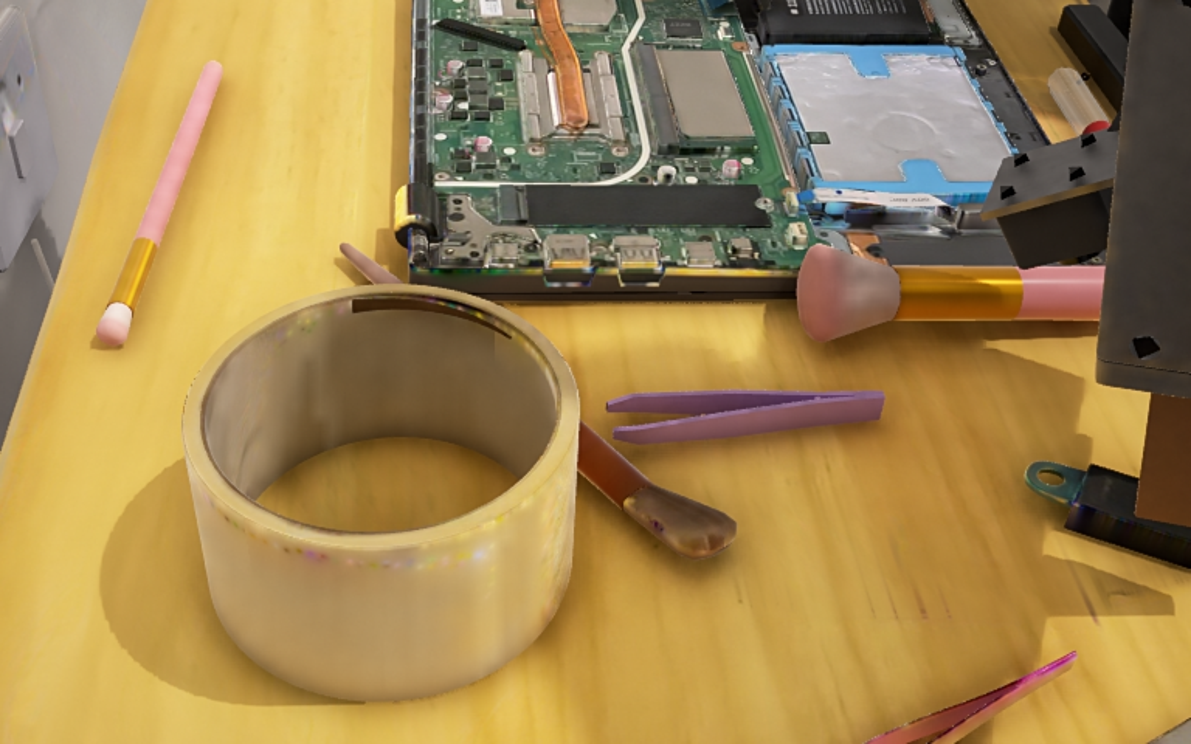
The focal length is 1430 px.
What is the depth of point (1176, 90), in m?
0.233
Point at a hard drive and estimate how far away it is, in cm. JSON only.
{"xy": [886, 146], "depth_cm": 48.4}
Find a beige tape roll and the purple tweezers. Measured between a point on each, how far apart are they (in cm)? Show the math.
Beige tape roll: at (345, 605), depth ≈ 29.8 cm
Purple tweezers: at (800, 413), depth ≈ 39.2 cm
Offset in the image plane ≈ 11.5 cm
Depth offset = 39.2 - 29.8 = 9.4 cm
Straight-line distance = sqrt(offset in the image plane^2 + depth offset^2) = sqrt(11.5^2 + 9.4^2) = 14.9 cm
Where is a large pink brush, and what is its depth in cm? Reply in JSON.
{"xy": [853, 295], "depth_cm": 40.8}
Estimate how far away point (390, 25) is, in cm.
55.8
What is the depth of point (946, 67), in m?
0.529
